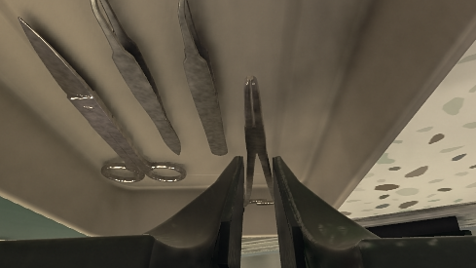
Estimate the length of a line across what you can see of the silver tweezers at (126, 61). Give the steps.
True size ≈ 1.0 cm
Opposite edges: (116, 66), (142, 55)
Size in the image = √((142 - 116)² + (66 - 55)²) = 28 px
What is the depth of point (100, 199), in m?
0.22
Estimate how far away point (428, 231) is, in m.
0.37
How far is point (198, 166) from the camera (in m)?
0.21
